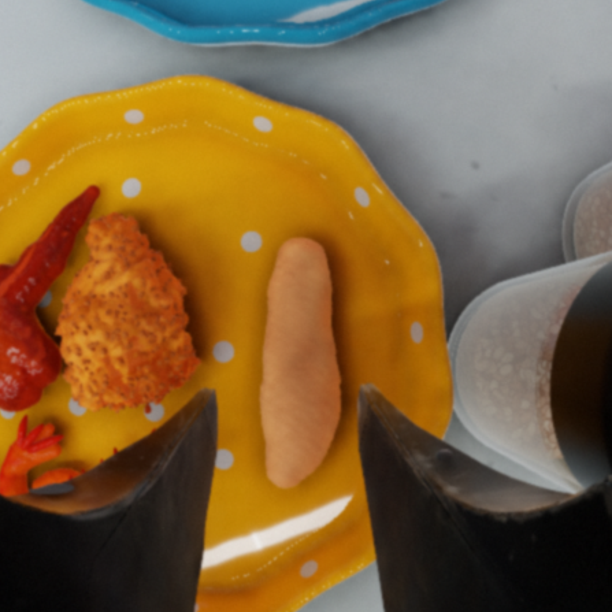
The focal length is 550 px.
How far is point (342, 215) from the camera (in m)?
0.182
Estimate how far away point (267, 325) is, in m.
0.176
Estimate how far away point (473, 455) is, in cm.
19.1
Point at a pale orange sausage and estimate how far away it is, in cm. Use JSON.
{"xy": [285, 386], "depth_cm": 17.0}
